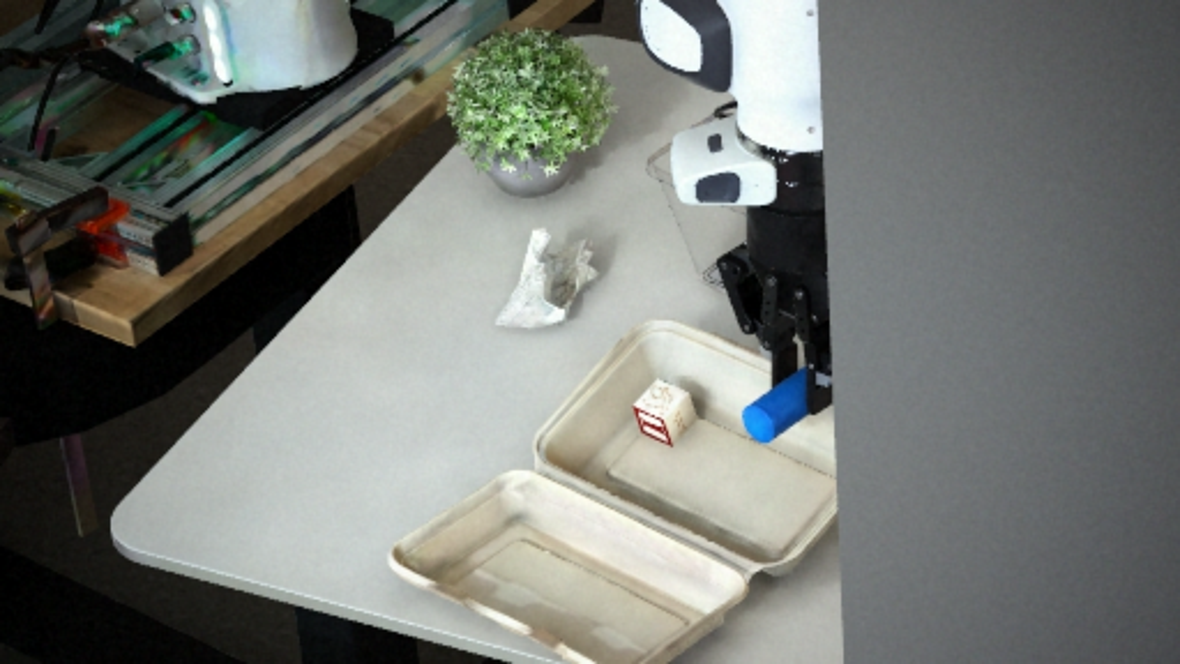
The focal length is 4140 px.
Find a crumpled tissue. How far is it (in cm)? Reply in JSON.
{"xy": [547, 289], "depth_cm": 313.5}
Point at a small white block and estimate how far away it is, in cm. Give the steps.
Location: (678, 413)
Endpoints: (643, 394), (686, 431)
Span in pixels = √((686 - 643)² + (431 - 394)²) = 57 px
True span ≈ 4.1 cm
Distance from the camera = focal length · true span / span in pixels = 4140 · 4.1 / 57 = 297.8 cm
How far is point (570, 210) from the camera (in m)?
3.270
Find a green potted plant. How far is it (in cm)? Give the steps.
Location: (531, 144)
Endpoints: (477, 161), (583, 42)
Span in pixels = √((583 - 477)² + (161 - 42)²) = 159 px
True span ≈ 12.6 cm
Distance from the camera = focal length · true span / span in pixels = 4140 · 12.6 / 159 = 328.1 cm
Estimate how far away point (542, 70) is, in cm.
322.2
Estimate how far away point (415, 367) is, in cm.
310.6
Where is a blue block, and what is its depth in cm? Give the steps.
Location: (787, 406)
Endpoints: (748, 431), (806, 390)
Span in pixels = √((806 - 748)² + (431 - 390)²) = 71 px
True span ≈ 4.9 cm
Distance from the camera = focal length · true span / span in pixels = 4140 · 4.9 / 71 = 285.7 cm
